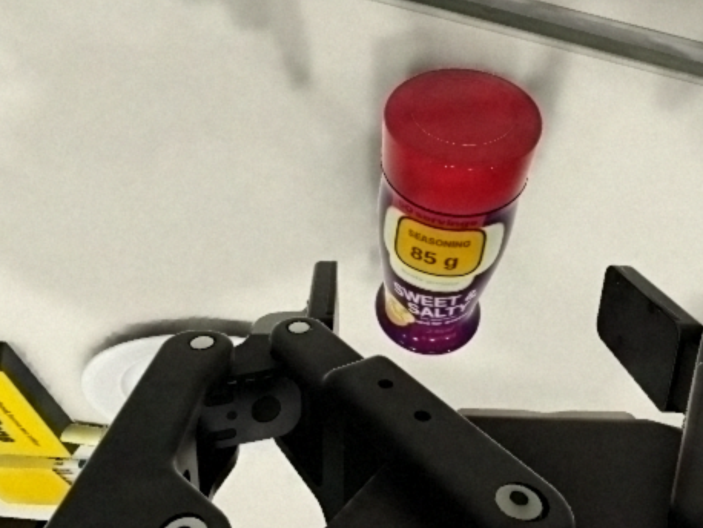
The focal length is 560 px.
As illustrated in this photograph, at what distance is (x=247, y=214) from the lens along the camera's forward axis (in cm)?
24.9

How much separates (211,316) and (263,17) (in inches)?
7.55

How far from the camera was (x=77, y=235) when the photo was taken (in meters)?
0.262

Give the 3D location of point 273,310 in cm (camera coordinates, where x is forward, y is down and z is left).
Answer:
(31.4, 2.5, 4.4)

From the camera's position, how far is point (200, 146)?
0.216m

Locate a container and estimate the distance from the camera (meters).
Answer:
(462, 247), 0.186 meters

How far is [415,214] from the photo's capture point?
0.590ft

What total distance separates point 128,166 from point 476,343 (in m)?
0.221

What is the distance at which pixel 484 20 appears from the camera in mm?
173

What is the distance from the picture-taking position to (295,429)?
0.386 ft

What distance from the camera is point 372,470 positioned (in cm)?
10.0

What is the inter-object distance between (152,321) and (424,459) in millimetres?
280

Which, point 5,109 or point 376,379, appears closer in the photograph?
point 376,379

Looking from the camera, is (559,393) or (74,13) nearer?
(74,13)

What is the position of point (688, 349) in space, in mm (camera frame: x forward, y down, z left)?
(122, 17, -71)

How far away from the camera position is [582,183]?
0.759ft

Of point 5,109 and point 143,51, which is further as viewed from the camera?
point 5,109

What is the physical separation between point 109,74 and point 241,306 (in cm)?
15.3
